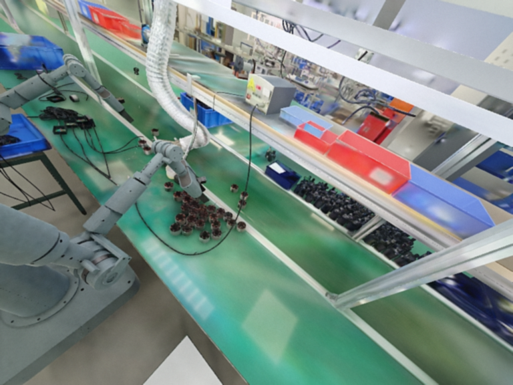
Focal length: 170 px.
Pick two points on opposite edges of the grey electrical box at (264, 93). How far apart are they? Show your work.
Physical span ≈ 18.0 cm
Opposite edges: (245, 90), (291, 99)
Apparent span = √((291 − 245)² + (99 − 90)²) = 47 px
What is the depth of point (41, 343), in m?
0.716
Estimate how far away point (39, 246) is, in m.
0.280
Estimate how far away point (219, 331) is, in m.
0.562
